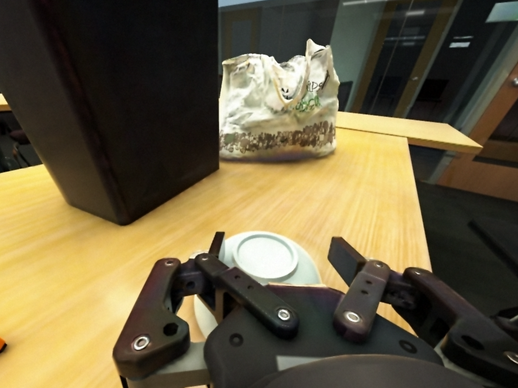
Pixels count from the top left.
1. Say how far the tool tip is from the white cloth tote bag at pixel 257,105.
42.7 cm
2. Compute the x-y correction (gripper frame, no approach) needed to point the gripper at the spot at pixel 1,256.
left 31.5 cm, down 4.9 cm
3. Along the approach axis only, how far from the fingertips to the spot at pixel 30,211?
13.4 cm
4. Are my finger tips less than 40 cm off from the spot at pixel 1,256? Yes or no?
yes
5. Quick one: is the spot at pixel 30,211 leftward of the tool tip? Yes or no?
yes
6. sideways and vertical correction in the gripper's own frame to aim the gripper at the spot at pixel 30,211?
left 36.5 cm, down 2.4 cm
